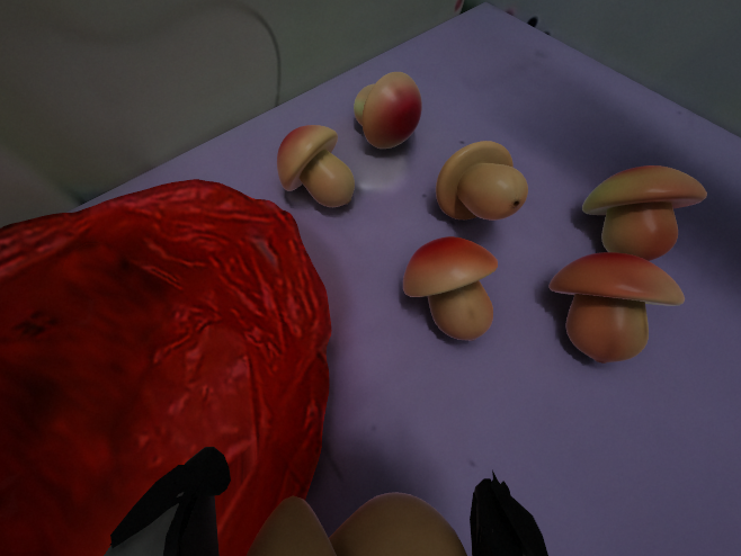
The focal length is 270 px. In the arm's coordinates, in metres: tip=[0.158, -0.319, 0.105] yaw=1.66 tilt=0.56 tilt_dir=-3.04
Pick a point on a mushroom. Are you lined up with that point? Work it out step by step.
Mushroom: at (617, 321)
Where the gripper would land: (341, 435)
Offset right in the image ≈ 0.184 m
Offset up in the image ≈ 0.072 m
Image right, in the arm's axes = (cos(yaw), sin(yaw)) = (cos(1.66), sin(1.66)) = (-0.089, 0.996)
Image up, in the arm's axes = (-sin(yaw), cos(yaw)) = (-0.996, -0.089)
Move = offset right * image right + offset up * image up = 0.184 * (-0.089, 0.996) + 0.072 * (-0.996, -0.089) = (-0.088, 0.177) m
Goal = tip + move = (0.158, -0.319) + (-0.088, 0.177) = (0.070, -0.142) m
Distance to move = sqrt((-0.088)^2 + 0.177^2) = 0.198 m
Lined up (within 0.02 m)? 0.198 >= 0.02, so no
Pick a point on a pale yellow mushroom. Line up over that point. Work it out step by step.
Pale yellow mushroom: at (466, 177)
Where the gripper would land: (341, 435)
Offset right in the image ≈ 0.105 m
Offset up in the image ≈ 0.188 m
Image right, in the arm's axes = (cos(yaw), sin(yaw)) = (cos(1.66), sin(1.66)) = (-0.089, 0.996)
Image up, in the arm's axes = (-sin(yaw), cos(yaw)) = (-0.996, -0.089)
Move = offset right * image right + offset up * image up = 0.105 * (-0.089, 0.996) + 0.188 * (-0.996, -0.089) = (-0.197, 0.088) m
Goal = tip + move = (0.158, -0.319) + (-0.197, 0.088) = (-0.039, -0.231) m
Distance to move = sqrt((-0.197)^2 + 0.088^2) = 0.216 m
Lined up before moving (within 0.02 m)? 0.216 >= 0.02, so no
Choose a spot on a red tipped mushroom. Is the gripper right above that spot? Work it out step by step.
Red tipped mushroom: at (385, 113)
Where the gripper would land: (341, 435)
Offset right in the image ≈ 0.044 m
Offset up in the image ≈ 0.261 m
Image right, in the arm's axes = (cos(yaw), sin(yaw)) = (cos(1.66), sin(1.66)) = (-0.089, 0.996)
Image up, in the arm's axes = (-sin(yaw), cos(yaw)) = (-0.996, -0.089)
Move = offset right * image right + offset up * image up = 0.044 * (-0.089, 0.996) + 0.261 * (-0.996, -0.089) = (-0.264, 0.021) m
Goal = tip + move = (0.158, -0.319) + (-0.264, 0.021) = (-0.106, -0.298) m
Distance to move = sqrt((-0.264)^2 + 0.021^2) = 0.265 m
Lined up (within 0.02 m)? 0.265 >= 0.02, so no
